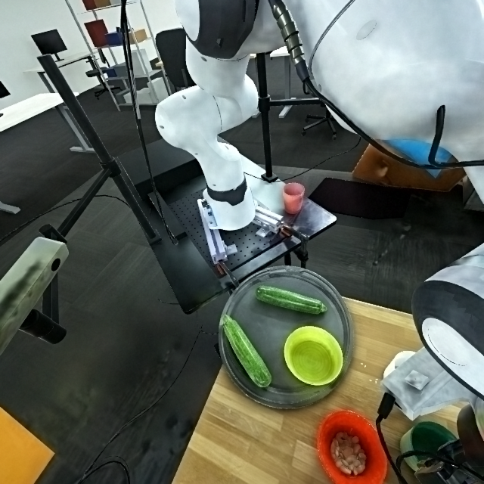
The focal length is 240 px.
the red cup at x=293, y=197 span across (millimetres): 67
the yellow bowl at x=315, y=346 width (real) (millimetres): 121
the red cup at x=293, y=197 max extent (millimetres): 111
